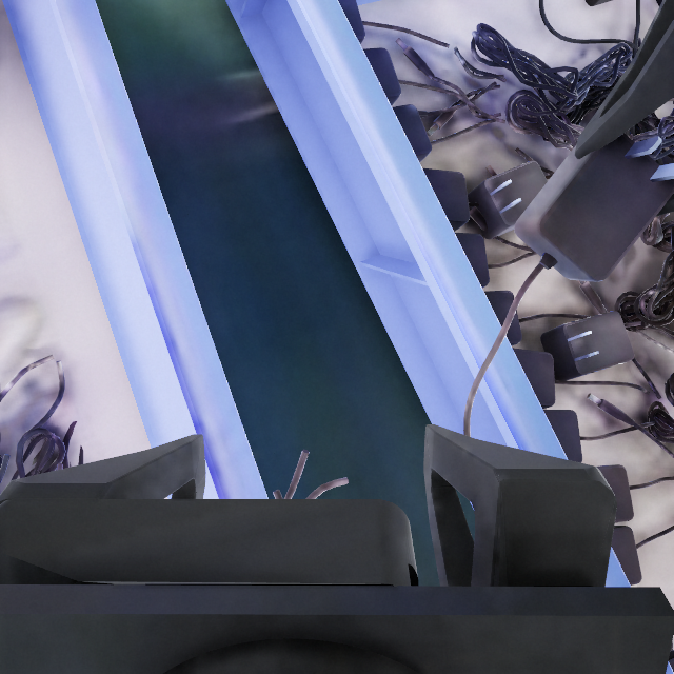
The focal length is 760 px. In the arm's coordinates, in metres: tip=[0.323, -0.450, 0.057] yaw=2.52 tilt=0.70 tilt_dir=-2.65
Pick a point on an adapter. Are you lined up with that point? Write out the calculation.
Adapter: at (616, 178)
Where the gripper would land, going straight down: (221, 481)
Error right in the picture ≈ 0.112 m
Error up in the picture ≈ 0.100 m
Picture right, in the arm's axes = (cos(yaw), sin(yaw)) = (cos(2.52), sin(2.52)) = (-0.813, 0.582)
Picture up, in the arm's axes = (-sin(yaw), cos(yaw)) = (-0.582, -0.813)
Move = error right × picture right + error up × picture up = 0.112 × (-0.813, 0.582) + 0.100 × (-0.582, -0.813) = (-0.149, -0.016) m
New position = tip + move = (0.323, -0.450) + (-0.149, -0.016) = (0.174, -0.466) m
Distance to move = √((-0.149)² + (-0.016)²) = 0.150 m
Lined up (within 0.02 m)? 0.150 ≥ 0.02, so no
